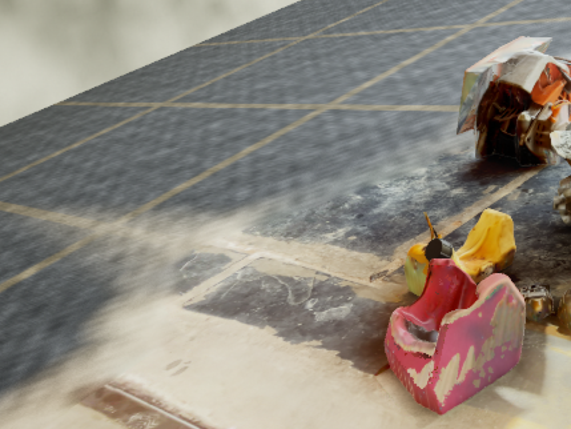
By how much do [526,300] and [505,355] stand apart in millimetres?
165

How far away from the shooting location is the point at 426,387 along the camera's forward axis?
126.4cm

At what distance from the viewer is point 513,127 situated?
6.750 ft

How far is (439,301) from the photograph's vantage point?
1.430m

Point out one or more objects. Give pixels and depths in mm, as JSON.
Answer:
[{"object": "red engine cover", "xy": [486, 344], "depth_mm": 1300}]

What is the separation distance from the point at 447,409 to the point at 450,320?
0.135 m

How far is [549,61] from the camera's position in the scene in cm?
197.7

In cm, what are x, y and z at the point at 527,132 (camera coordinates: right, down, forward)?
(57.8, -19.5, 197.9)

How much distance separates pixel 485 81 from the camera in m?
2.029

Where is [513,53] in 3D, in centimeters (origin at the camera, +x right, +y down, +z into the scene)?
(56.1, -39.4, 204.1)

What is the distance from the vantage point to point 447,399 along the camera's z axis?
1263 millimetres

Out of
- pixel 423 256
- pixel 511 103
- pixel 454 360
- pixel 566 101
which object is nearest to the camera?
pixel 454 360

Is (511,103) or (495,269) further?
(511,103)

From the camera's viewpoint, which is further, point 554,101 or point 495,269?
point 554,101

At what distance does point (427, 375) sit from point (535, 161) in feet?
3.052

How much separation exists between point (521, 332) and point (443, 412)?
0.194 metres

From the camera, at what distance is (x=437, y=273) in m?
1.438

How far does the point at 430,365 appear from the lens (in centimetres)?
127.8
